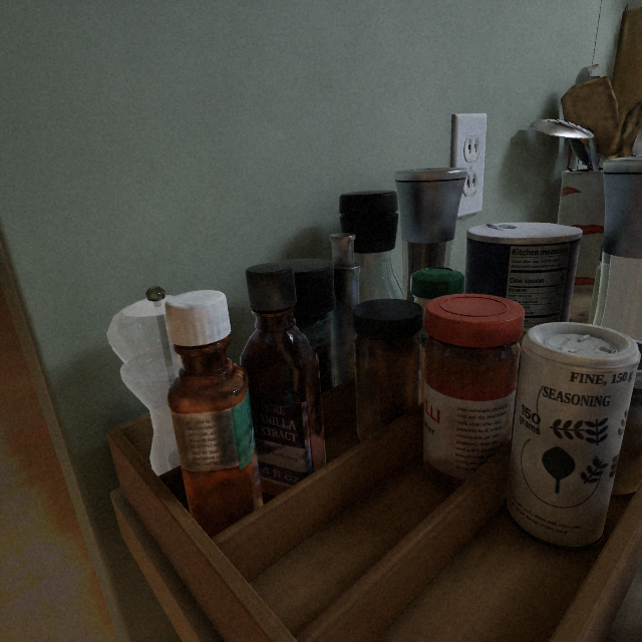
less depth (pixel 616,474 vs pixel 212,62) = pixel 616,474
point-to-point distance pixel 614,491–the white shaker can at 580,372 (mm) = 117
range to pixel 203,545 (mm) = 192
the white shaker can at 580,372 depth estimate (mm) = 191
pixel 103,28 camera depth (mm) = 248
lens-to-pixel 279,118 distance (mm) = 337
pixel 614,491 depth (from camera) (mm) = 255
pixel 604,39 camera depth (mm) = 697
